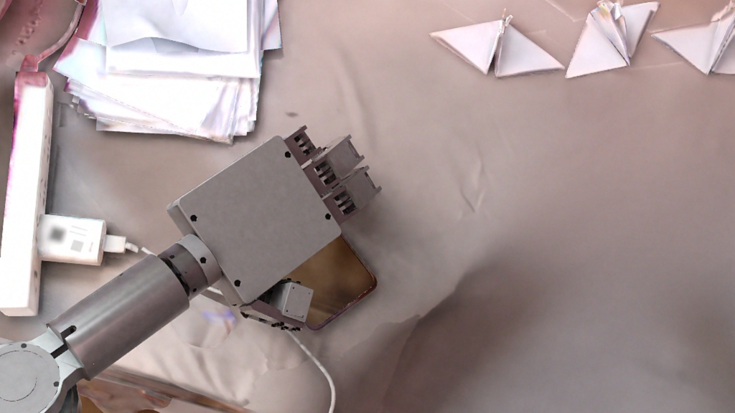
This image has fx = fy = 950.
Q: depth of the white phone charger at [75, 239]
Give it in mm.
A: 856 mm
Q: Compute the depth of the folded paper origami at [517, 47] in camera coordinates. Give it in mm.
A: 982 mm
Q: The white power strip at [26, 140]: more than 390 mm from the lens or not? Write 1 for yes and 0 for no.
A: 1
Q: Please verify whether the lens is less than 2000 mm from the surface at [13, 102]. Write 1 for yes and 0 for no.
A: 1
